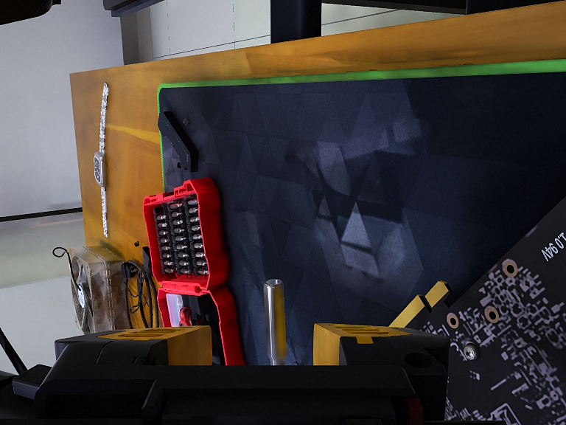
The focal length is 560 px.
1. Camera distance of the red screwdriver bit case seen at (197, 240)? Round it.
49 cm
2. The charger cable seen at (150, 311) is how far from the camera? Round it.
65 cm
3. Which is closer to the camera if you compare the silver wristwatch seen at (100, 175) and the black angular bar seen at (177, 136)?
the black angular bar
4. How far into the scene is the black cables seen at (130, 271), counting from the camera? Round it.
70 cm
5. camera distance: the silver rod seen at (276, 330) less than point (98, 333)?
nope
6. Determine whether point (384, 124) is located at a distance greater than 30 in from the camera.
nope
